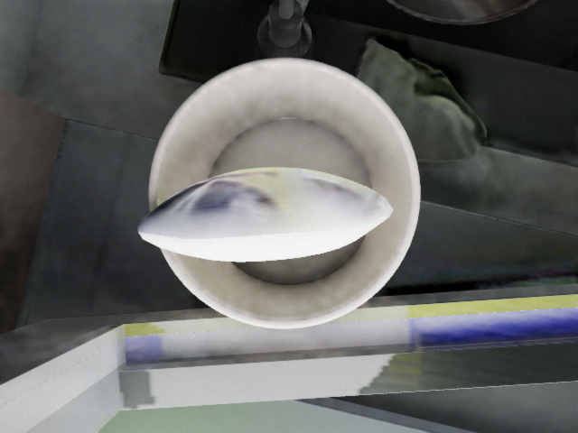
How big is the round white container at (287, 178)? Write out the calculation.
Actual size ≈ 13.5 cm
Opposite edges: (188, 288), (380, 97)
Size in pixels = √((380 - 188)² + (288 - 97)²) = 271 px
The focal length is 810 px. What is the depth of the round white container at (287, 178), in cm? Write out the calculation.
Distance = focal length · actual size / size in pixels = 810 · 13.5 / 271 = 40.4 cm
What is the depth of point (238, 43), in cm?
58.7
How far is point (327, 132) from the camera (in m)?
0.50
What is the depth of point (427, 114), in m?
0.56
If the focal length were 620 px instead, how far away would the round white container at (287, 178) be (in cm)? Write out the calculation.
Distance = focal length · actual size / size in pixels = 620 · 13.5 / 271 = 30.9 cm
